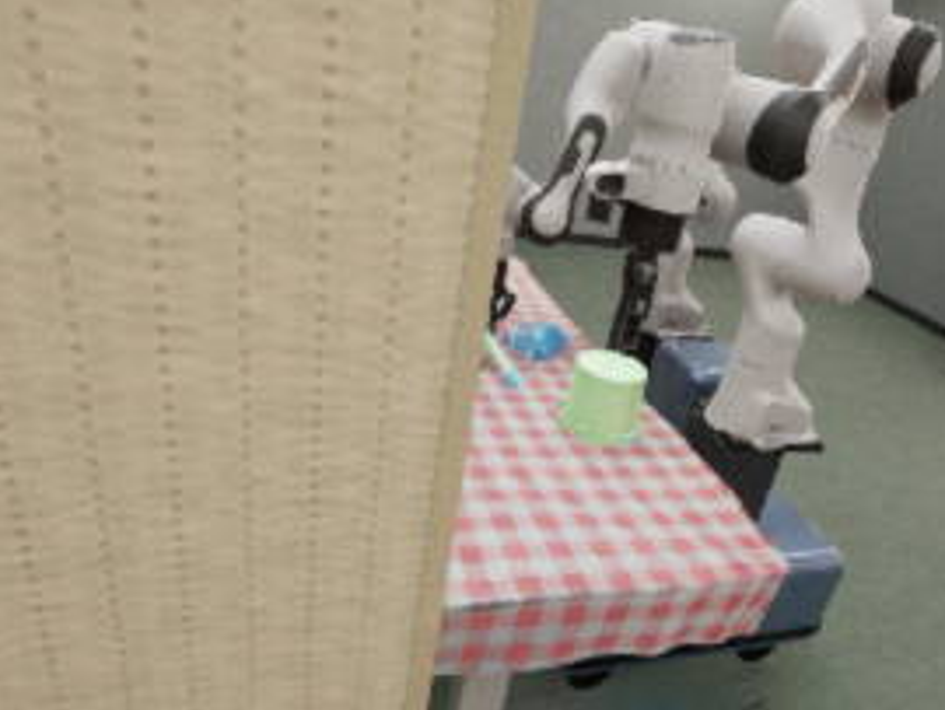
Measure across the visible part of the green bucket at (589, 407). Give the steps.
Actual size ≈ 16.5 cm
Opposite edges: (591, 441), (621, 353)
Size in the image = √((621 − 591)² + (441 − 353)²) = 93 px
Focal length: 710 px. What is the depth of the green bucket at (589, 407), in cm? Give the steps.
Distance from the camera = focal length × actual size / size in the image = 710 × 16.5 / 93 = 126.0 cm
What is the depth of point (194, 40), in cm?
46.3
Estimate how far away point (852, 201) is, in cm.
115.6
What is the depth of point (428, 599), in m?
0.770
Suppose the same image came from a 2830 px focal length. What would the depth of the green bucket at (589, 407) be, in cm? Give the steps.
Distance from the camera = focal length × actual size / size in the image = 2830 × 16.5 / 93 = 502.1 cm
